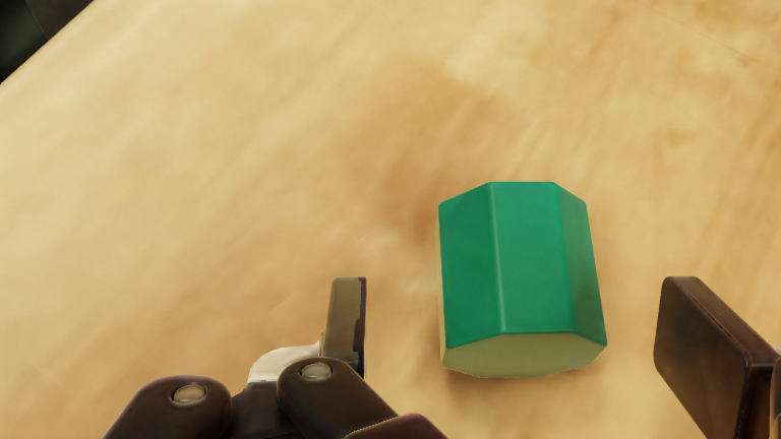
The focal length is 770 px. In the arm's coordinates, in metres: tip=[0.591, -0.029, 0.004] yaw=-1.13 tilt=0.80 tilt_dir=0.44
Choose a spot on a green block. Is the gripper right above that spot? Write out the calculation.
Green block: pixel (520, 239)
Going straight down, the gripper lands at: (486, 352)
Gap right in the picture: about 0.004 m
Gap up in the picture: about 0.015 m
Picture right, in the arm's axes = (cos(yaw), sin(yaw)) = (cos(-1.13), sin(-1.13)) = (0.427, -0.904)
Picture up, in the arm's axes = (-sin(yaw), cos(yaw)) = (0.904, 0.427)
Move = gap right * picture right + gap up * picture up = 0.004 * (0.427, -0.904) + 0.015 * (0.904, 0.427) = (0.015, 0.003) m
Goal = tip + move = (0.591, -0.029) + (0.015, 0.003) = (0.606, -0.026) m
Length of the move = sqrt(0.015^2 + 0.003^2) = 0.015 m
Lined up (within 0.02 m)? 0.015 < 0.02, so yes
